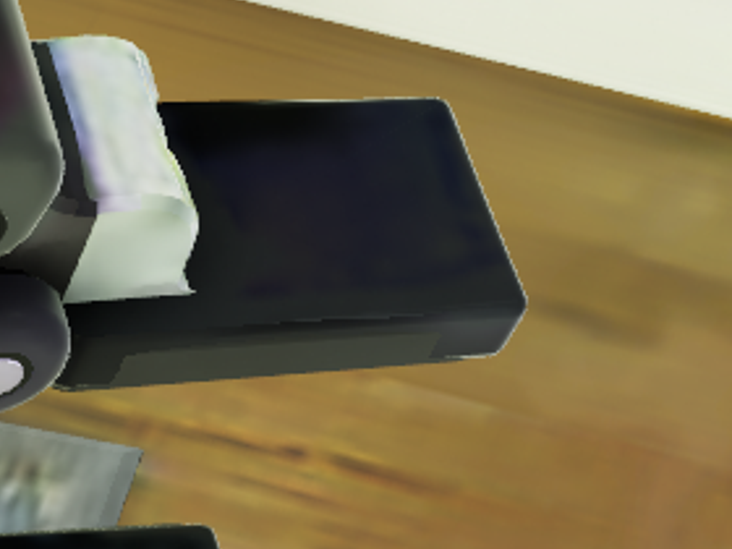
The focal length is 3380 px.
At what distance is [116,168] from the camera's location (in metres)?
0.239

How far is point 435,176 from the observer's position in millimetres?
265

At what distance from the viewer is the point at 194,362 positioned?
251 mm

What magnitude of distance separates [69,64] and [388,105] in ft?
0.109

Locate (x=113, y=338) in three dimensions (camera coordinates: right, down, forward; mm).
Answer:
(-18, 5, 246)

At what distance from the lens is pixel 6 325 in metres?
0.236

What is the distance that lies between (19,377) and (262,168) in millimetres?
30

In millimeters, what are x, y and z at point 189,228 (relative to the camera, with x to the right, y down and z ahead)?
(-13, -3, 243)

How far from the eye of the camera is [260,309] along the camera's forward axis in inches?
9.89

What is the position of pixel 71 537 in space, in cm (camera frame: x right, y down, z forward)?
(-2.7, 2.4, 31.1)

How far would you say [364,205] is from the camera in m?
0.261

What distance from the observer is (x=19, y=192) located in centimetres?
22.2

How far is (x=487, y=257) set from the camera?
0.857ft

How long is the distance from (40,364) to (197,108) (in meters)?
0.030

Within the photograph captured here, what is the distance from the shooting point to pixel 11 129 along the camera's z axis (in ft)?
0.717
